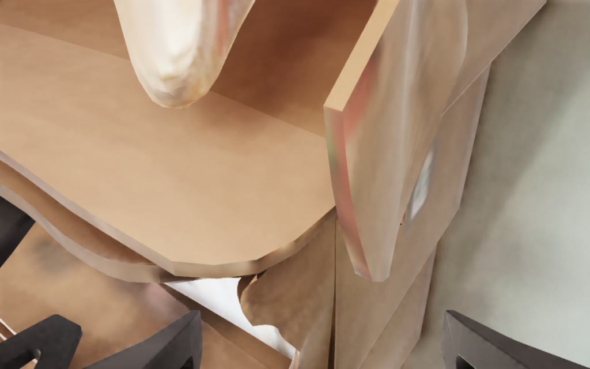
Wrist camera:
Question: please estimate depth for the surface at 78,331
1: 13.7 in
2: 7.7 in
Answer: 2

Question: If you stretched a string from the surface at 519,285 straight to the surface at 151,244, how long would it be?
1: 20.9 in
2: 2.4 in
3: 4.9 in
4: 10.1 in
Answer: 4

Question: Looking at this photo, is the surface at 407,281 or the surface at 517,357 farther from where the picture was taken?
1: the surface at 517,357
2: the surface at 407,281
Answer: 2

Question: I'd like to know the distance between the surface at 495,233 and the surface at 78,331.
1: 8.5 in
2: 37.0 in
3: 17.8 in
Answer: 1

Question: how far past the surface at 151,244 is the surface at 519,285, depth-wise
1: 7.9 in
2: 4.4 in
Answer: 1

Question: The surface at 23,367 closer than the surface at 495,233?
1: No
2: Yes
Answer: 1

